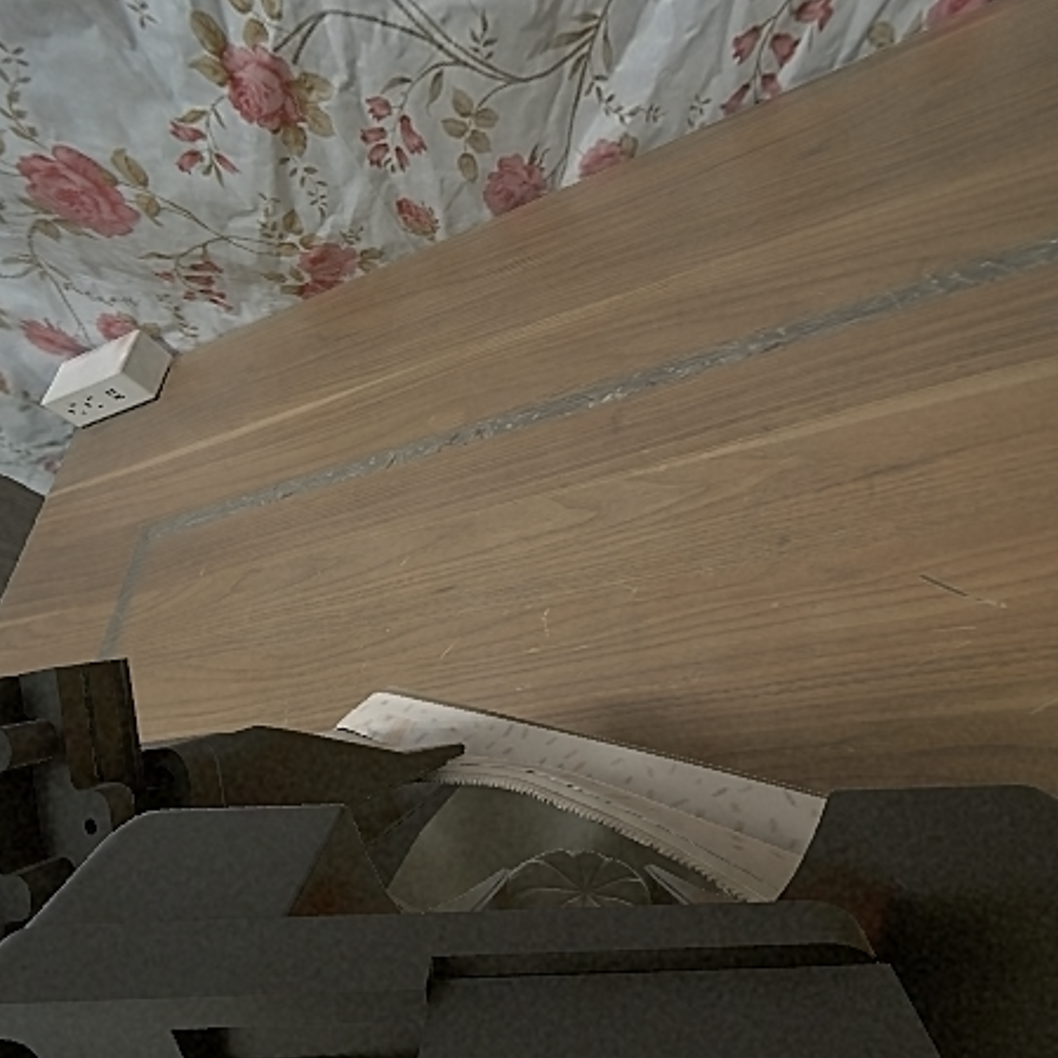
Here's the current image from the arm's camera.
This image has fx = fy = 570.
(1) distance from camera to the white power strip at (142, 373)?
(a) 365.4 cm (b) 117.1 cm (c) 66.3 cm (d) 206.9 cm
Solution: c
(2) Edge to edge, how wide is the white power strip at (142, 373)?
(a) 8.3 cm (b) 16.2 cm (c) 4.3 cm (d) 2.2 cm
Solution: a
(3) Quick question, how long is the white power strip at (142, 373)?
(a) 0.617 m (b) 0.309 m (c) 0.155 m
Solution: c
